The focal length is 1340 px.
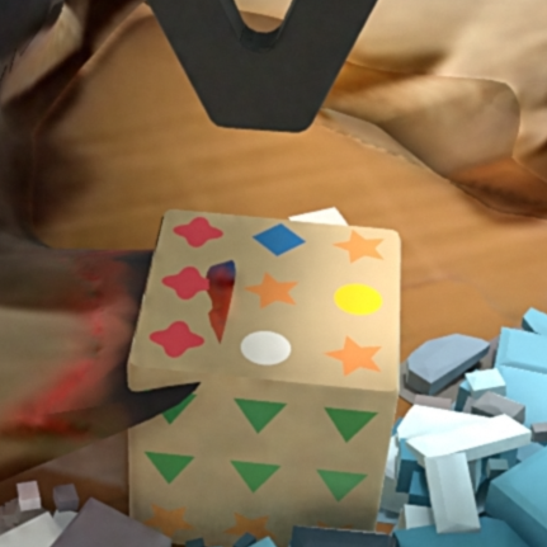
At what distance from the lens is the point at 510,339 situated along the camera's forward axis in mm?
354

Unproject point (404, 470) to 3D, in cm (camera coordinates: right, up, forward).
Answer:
(3.0, -4.5, 30.7)

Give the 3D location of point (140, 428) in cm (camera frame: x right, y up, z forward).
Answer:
(-2.8, -3.3, 28.1)

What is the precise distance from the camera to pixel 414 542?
11.22 inches

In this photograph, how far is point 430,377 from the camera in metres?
0.344

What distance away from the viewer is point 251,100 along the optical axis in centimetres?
19.2

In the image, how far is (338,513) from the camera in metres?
0.293

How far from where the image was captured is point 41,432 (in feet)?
0.927

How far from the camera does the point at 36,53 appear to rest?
406 mm

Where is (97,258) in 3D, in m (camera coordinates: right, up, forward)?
(-0.042, 0.004, 0.317)

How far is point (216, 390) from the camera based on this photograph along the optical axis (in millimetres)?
273

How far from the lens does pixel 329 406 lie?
273 millimetres
